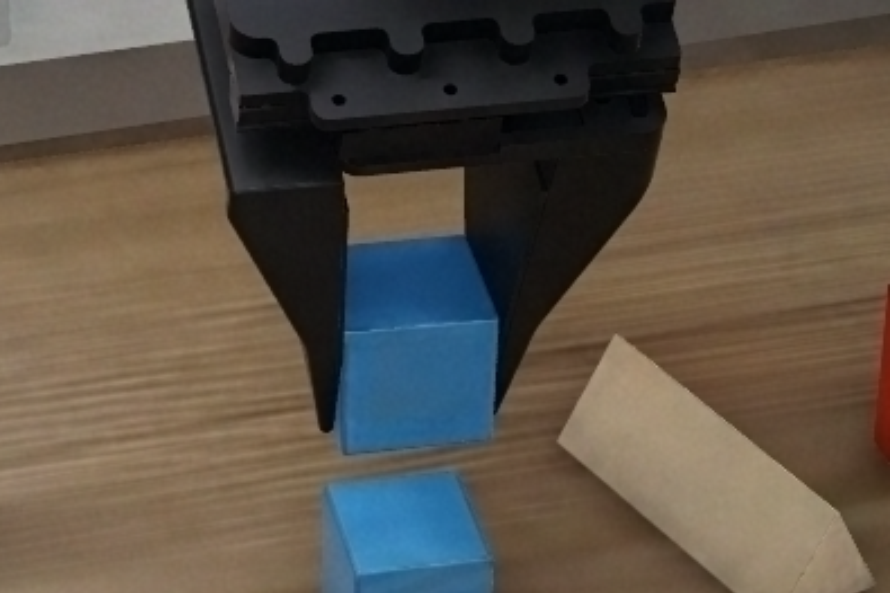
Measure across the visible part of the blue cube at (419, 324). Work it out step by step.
True span ~ 4.1 cm
Endpoints: (412, 448), (424, 239)
Apparent span = sqrt((424 - 412)**2 + (448 - 239)**2) = 209 px
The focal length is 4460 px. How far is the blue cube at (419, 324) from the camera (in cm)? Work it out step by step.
Depth = focal length * true span / apparent span = 4460 * 4.1 / 209 = 87.5 cm
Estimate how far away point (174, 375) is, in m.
0.969
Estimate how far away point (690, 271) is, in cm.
100.6
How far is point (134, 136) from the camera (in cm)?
105.1
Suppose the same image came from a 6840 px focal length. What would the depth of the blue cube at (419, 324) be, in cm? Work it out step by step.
Depth = focal length * true span / apparent span = 6840 * 4.1 / 209 = 134.2 cm
